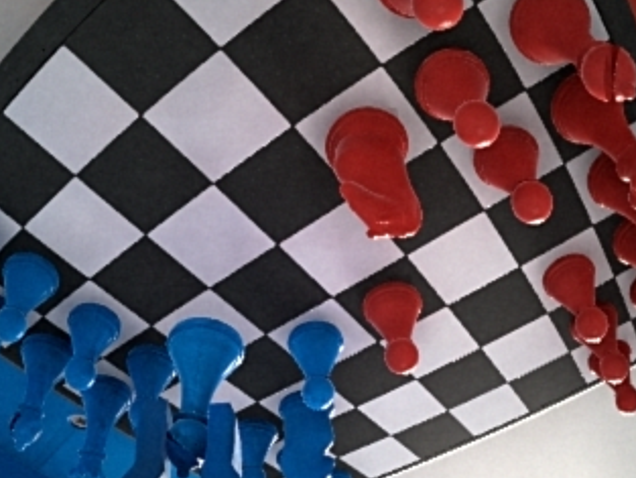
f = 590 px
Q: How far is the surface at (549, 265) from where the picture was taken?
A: It's roughly 5.6 inches from the lens.
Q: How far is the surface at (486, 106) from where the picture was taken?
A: It's roughly 3.7 inches from the lens.
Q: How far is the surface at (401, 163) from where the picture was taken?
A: It's roughly 4.3 inches from the lens.
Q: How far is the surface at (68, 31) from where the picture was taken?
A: It's roughly 3.9 inches from the lens.
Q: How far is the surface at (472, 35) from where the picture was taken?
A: It's roughly 4.2 inches from the lens.
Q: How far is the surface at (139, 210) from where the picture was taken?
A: It's roughly 5.0 inches from the lens.
